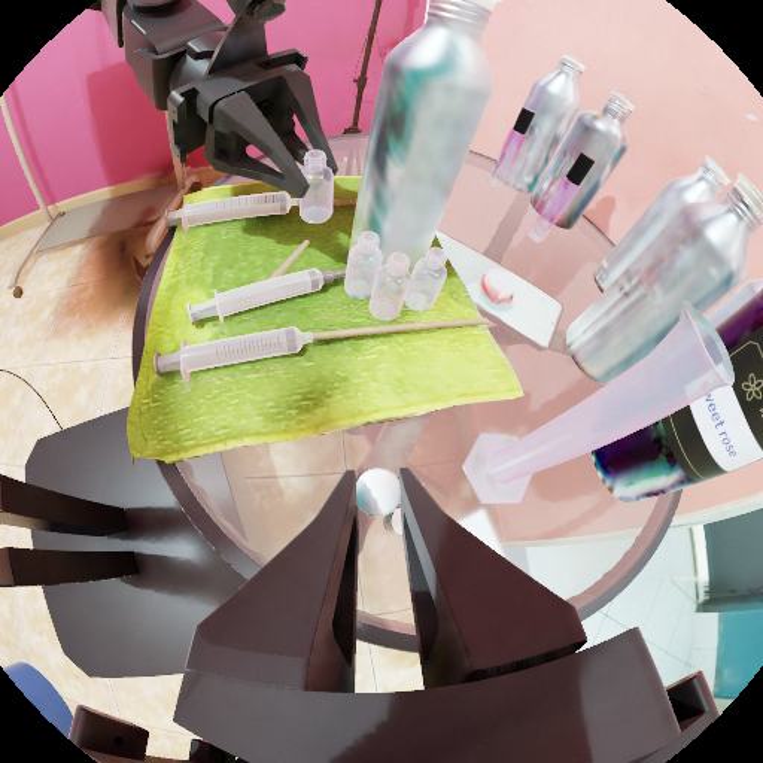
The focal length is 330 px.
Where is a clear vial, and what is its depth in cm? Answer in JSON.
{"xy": [383, 294], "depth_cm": 20.7}
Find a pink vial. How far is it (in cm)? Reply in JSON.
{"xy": [505, 166], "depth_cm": 34.2}
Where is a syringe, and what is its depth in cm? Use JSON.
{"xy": [264, 203], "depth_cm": 24.8}
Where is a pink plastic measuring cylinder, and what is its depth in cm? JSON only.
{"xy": [665, 382], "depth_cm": 7.1}
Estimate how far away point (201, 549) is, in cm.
51.8
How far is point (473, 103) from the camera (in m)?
0.12
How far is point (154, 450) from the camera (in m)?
0.16
